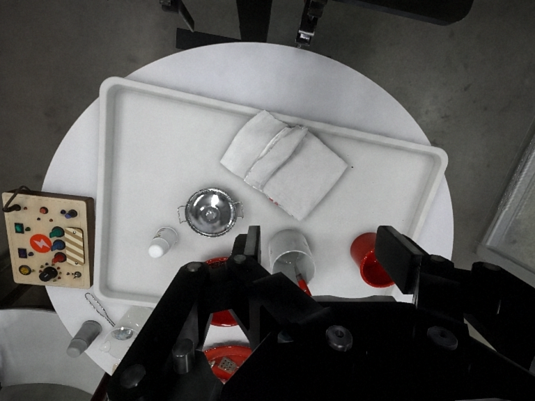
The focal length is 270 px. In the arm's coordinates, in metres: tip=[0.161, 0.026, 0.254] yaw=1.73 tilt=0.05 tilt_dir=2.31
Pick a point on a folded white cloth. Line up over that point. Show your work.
Folded white cloth: pixel (283, 168)
Going straight down, the gripper lands at: (274, 159)
Error right in the image: about 0.016 m
Error up in the image: about -0.020 m
Image right, in the arm's axes = (cos(yaw), sin(yaw)) = (cos(1.73), sin(1.73)) = (-0.159, 0.987)
Image up, in the arm's axes = (-sin(yaw), cos(yaw)) = (-0.987, -0.159)
Move = error right * image right + error up * image up = 0.016 * (-0.159, 0.987) + (-0.020) * (-0.987, -0.159) = (0.017, 0.019) m
Target = tip + move = (0.161, 0.026) + (0.017, 0.019) = (0.178, 0.045) m
Distance to move = sqrt(0.017^2 + 0.019^2) = 0.025 m
Already lined up (within 0.02 m)? 0.025 >= 0.02, so no
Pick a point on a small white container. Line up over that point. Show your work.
Small white container: pixel (159, 248)
Going straight down, the gripper lands at: (274, 159)
Error right in the image: about -0.212 m
Error up in the image: about -0.157 m
Image right, in the arm's axes = (cos(yaw), sin(yaw)) = (cos(1.73), sin(1.73)) = (-0.159, 0.987)
Image up, in the arm's axes = (-sin(yaw), cos(yaw)) = (-0.987, -0.159)
Move = error right * image right + error up * image up = -0.212 * (-0.159, 0.987) + (-0.157) * (-0.987, -0.159) = (0.189, -0.184) m
Target = tip + move = (0.161, 0.026) + (0.189, -0.184) = (0.350, -0.158) m
Distance to move = sqrt(0.189^2 + (-0.184)^2) = 0.264 m
Already lined up (within 0.02 m)? 0.264 >= 0.02, so no
